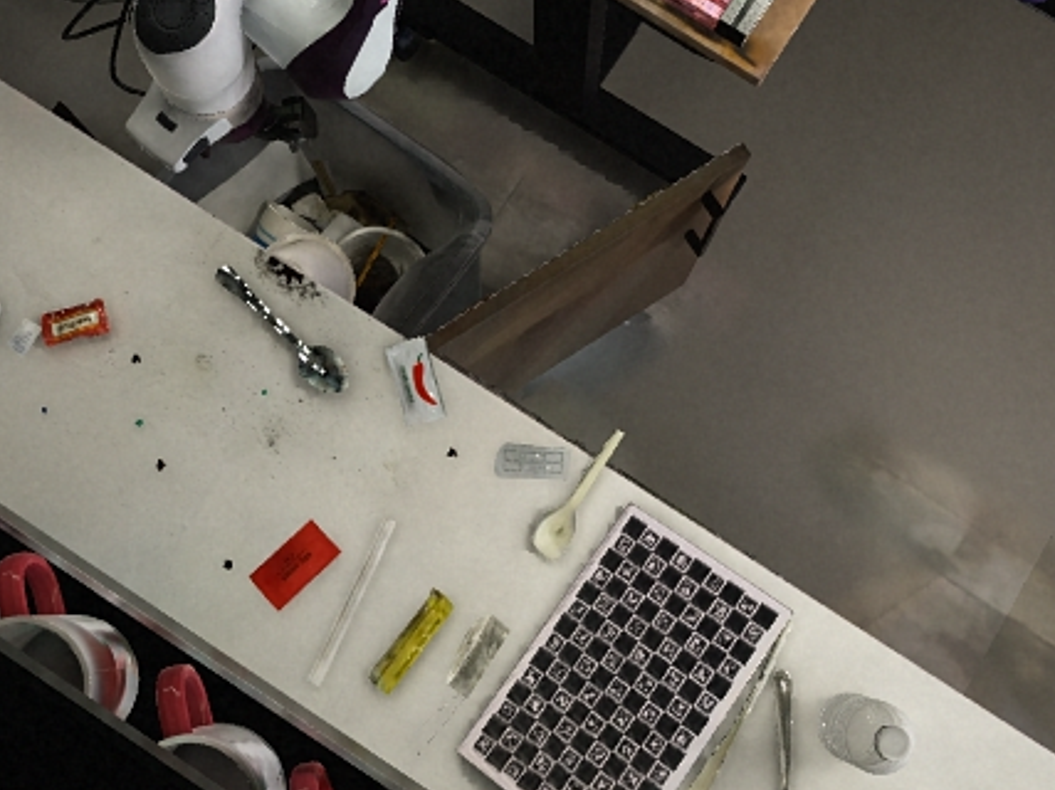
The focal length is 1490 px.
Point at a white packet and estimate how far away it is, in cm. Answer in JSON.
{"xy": [411, 359], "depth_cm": 156.1}
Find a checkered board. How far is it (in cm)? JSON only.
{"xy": [606, 771], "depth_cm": 143.5}
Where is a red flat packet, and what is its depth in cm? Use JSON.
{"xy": [292, 566], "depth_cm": 151.3}
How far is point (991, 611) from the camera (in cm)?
237.7
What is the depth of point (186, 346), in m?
1.564
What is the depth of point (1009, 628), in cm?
237.2
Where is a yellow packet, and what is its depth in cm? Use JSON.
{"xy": [396, 670], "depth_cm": 149.0}
